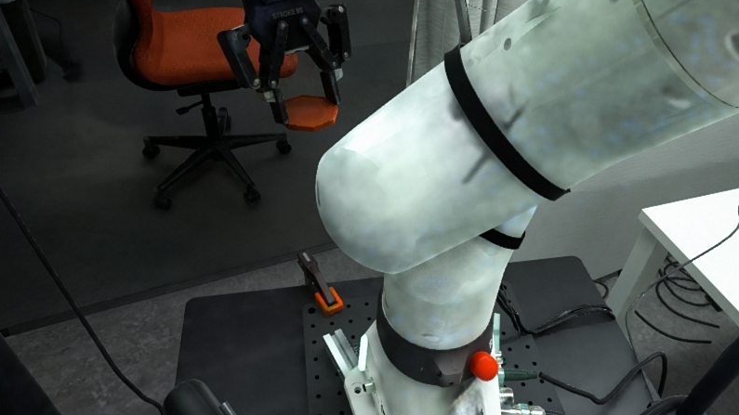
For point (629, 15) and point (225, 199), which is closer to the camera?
point (629, 15)

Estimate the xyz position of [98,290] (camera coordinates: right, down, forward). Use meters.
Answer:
(-0.872, 0.267, 1.809)

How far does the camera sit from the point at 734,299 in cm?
87.5

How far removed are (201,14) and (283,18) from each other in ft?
5.57

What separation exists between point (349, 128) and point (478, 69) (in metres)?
2.25

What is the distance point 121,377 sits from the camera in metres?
0.57

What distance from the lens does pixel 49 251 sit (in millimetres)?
1931

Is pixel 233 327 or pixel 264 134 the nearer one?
pixel 233 327

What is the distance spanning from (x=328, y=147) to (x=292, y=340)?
1.74 meters

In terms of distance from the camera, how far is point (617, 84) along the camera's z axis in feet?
0.78

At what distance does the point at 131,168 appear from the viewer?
89.40 inches

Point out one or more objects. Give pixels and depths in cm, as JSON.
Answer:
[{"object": "orange octagonal lid", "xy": [311, 118], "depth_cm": 58.7}, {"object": "orange office chair", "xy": [176, 38], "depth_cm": 195.2}]

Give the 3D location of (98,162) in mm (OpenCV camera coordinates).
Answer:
(-1114, -185, 2293)

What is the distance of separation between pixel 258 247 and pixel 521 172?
1.74 m

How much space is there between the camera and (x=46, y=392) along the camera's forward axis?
1549 mm

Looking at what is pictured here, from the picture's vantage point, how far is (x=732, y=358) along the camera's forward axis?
0.54 m

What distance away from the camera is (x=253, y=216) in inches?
81.56
